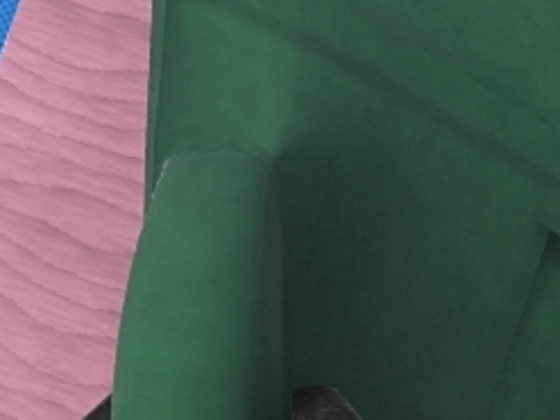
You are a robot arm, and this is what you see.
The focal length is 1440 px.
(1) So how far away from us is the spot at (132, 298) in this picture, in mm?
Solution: 118
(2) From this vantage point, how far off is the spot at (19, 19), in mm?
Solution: 221
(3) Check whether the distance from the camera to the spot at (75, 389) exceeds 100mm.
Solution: yes
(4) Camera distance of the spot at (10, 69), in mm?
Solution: 219
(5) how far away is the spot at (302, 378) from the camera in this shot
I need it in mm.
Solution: 135
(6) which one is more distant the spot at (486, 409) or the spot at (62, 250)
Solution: spot at (62, 250)
